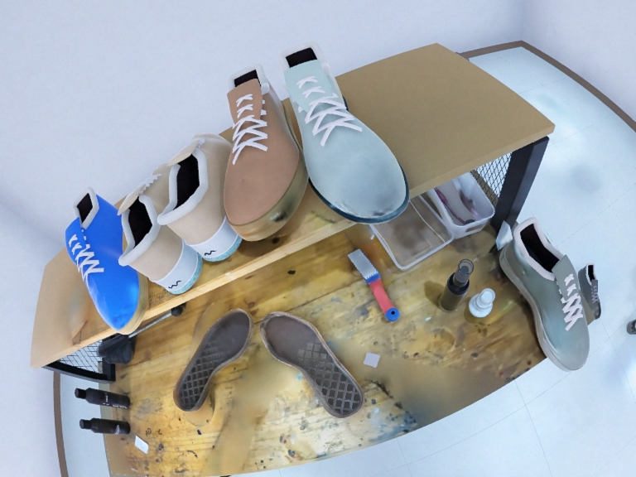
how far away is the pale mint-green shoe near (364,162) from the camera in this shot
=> About 26.0 cm.
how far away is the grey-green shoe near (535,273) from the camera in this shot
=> About 37.6 cm.
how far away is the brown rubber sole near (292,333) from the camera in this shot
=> About 53.2 cm.
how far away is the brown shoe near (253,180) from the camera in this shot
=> About 28.1 cm.
